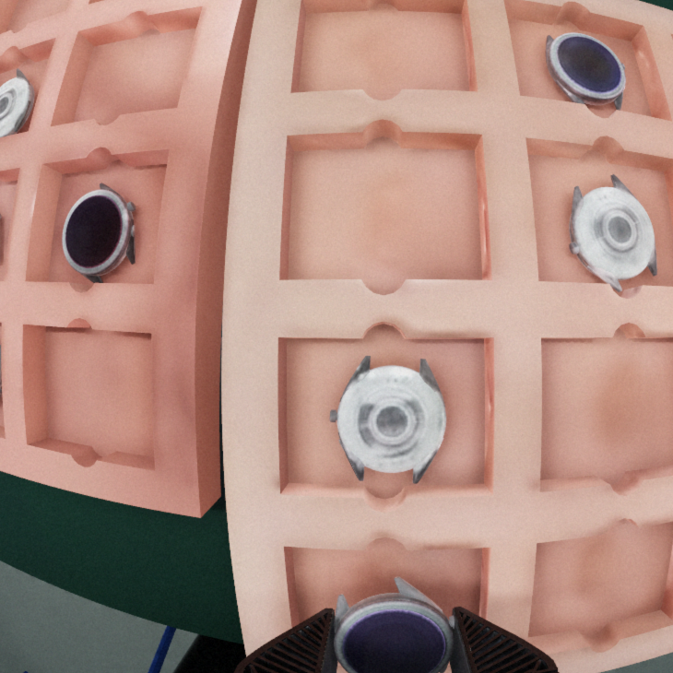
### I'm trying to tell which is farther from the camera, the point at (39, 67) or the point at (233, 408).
point at (39, 67)

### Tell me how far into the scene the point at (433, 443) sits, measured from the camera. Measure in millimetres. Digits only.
167

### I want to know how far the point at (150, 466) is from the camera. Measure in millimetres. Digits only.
190

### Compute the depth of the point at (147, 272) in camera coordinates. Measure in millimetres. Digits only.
202

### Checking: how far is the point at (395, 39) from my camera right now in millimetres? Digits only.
185

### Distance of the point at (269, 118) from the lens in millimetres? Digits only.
172

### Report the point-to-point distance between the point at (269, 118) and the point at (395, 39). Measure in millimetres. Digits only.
77

